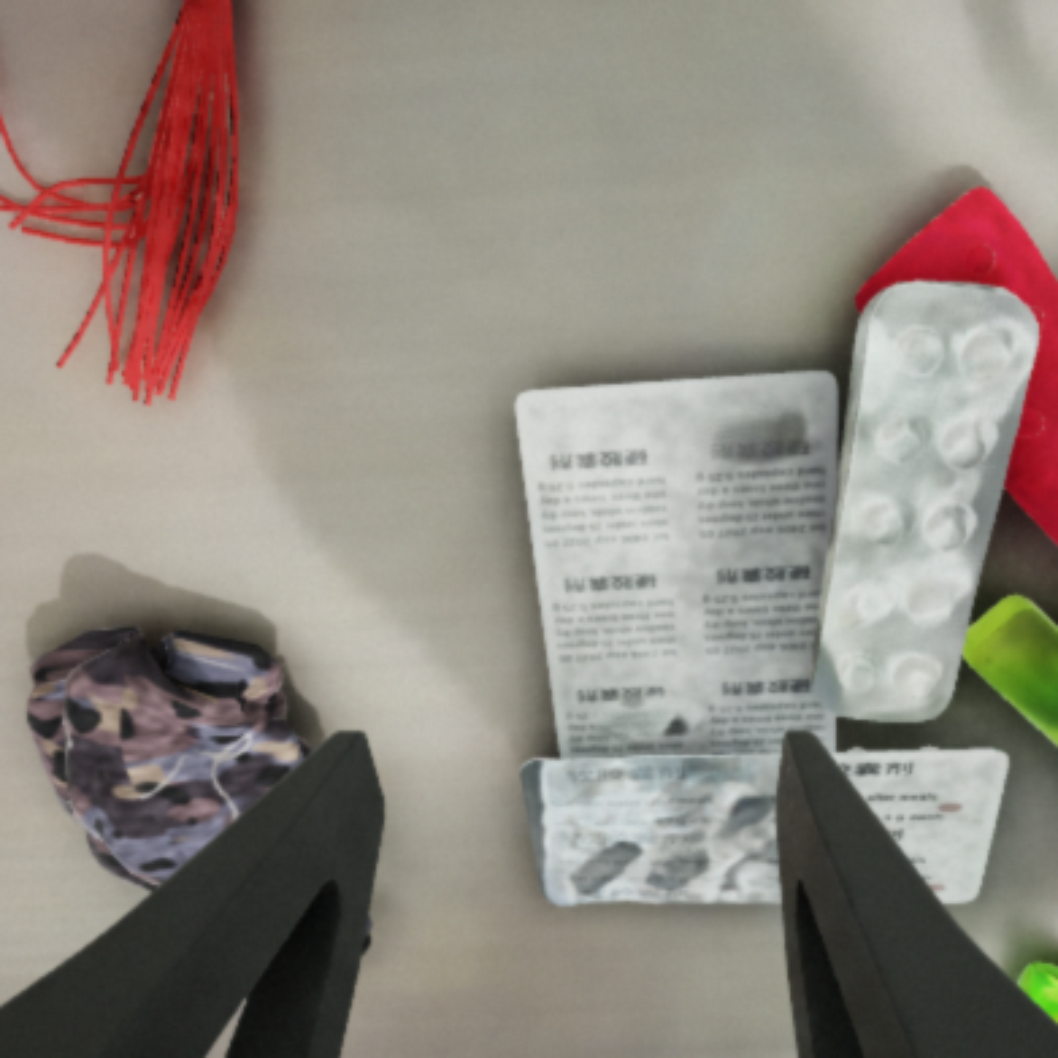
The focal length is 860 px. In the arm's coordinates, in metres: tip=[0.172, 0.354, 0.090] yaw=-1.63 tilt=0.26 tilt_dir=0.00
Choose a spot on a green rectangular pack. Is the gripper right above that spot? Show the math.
Green rectangular pack: pixel (994, 645)
Where the gripper would land: (617, 530)
Gap right in the image ≈ 0.078 m
Gap up in the image ≈ -0.023 m
Image right, in the arm's axes = (cos(yaw), sin(yaw)) = (cos(-1.63), sin(-1.63)) = (-0.059, -0.998)
Image up, in the arm's axes = (-sin(yaw), cos(yaw)) = (0.998, -0.059)
Move = gap right × image right + gap up × image up = 0.078 × (-0.059, -0.998) + (-0.023) × (0.998, -0.059) = (-0.028, -0.076) m
New position = tip + move = (0.172, 0.354) + (-0.028, -0.076) = (0.144, 0.278) m
Distance to move = √((-0.028)² + (-0.076)²) = 0.081 m
Lined up (within 0.02 m)? 0.081 ≥ 0.02, so no
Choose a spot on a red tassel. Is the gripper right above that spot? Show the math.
Red tassel: pixel (163, 169)
Where the gripper would land: (617, 530)
Gap right in the image ≈ -0.080 m
Gap up in the image ≈ 0.067 m
Image right, in the arm's axes = (cos(yaw), sin(yaw)) = (cos(-1.63), sin(-1.63)) = (-0.059, -0.998)
Image up, in the arm's axes = (-sin(yaw), cos(yaw)) = (0.998, -0.059)
Move = gap right × image right + gap up × image up = -0.080 × (-0.059, -0.998) + 0.067 × (0.998, -0.059) = (0.072, 0.076) m
New position = tip + move = (0.172, 0.354) + (0.072, 0.076) = (0.244, 0.430) m
Distance to move = √(0.072² + 0.076²) = 0.105 m
Lined up (within 0.02 m)? 0.105 ≥ 0.02, so no
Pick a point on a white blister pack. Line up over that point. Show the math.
White blister pack: pixel (902, 634)
Where the gripper would land: (617, 530)
Gap right in the image ≈ 0.057 m
Gap up in the image ≈ -0.019 m
Image right, in the arm's axes = (cos(yaw), sin(yaw)) = (cos(-1.63), sin(-1.63)) = (-0.059, -0.998)
Image up, in the arm's axes = (-sin(yaw), cos(yaw)) = (0.998, -0.059)
Move = gap right × image right + gap up × image up = 0.057 × (-0.059, -0.998) + (-0.019) × (0.998, -0.059) = (-0.022, -0.056) m
New position = tip + move = (0.172, 0.354) + (-0.022, -0.056) = (0.150, 0.298) m
Distance to move = √((-0.022)² + (-0.056)²) = 0.060 m
Lined up to begin with (within 0.02 m)? 0.060 ≥ 0.02, so no
